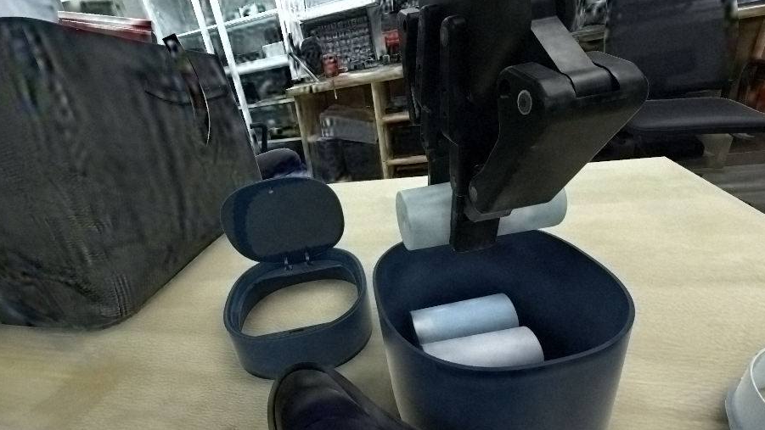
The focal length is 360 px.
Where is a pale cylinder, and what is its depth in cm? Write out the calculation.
Pixel: (432, 210)
Opposite edges: (421, 186), (431, 246)
Size in pixels = √((431 - 421)² + (246 - 186)²) = 61 px
Actual size ≈ 3.2 cm
Distance = focal length × actual size / size in pixels = 360 × 3.2 / 61 = 18.9 cm
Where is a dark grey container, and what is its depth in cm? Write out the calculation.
Pixel: (70, 177)
Opposite edges: (25, 16), (132, 312)
Size in pixels = √((132 - 25)² + (312 - 16)²) = 315 px
Actual size ≈ 30.3 cm
Distance = focal length × actual size / size in pixels = 360 × 30.3 / 315 = 34.6 cm
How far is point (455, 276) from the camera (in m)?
0.30
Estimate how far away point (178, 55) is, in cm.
40.3
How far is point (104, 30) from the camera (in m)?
0.47
